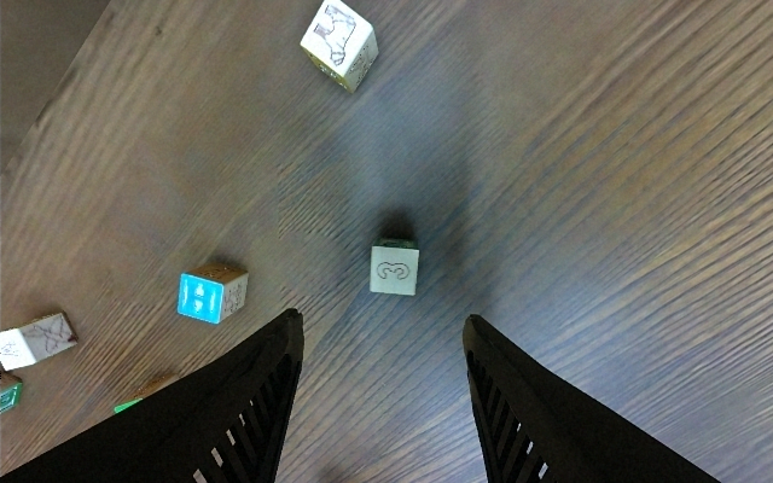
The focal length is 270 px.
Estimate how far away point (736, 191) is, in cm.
17.3
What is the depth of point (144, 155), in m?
0.20
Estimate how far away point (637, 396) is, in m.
0.20
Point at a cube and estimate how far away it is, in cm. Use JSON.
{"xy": [396, 255], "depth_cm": 16.8}
